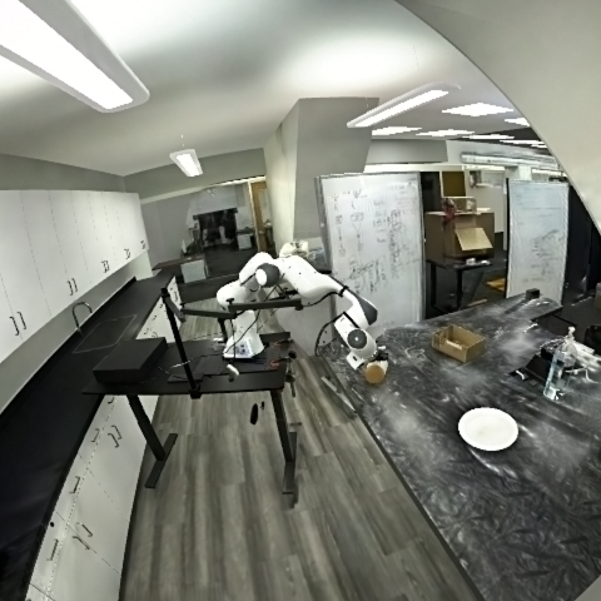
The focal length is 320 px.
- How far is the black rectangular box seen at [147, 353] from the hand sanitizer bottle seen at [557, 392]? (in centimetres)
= 208
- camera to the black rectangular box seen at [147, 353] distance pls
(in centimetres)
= 172
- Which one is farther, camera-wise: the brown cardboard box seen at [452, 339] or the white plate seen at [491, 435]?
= brown cardboard box
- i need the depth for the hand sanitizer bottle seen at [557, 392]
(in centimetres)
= 97
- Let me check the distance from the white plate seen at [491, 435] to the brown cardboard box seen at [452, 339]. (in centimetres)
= 74
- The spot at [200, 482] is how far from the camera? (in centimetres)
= 202
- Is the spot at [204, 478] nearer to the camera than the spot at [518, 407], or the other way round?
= spot at [518, 407]
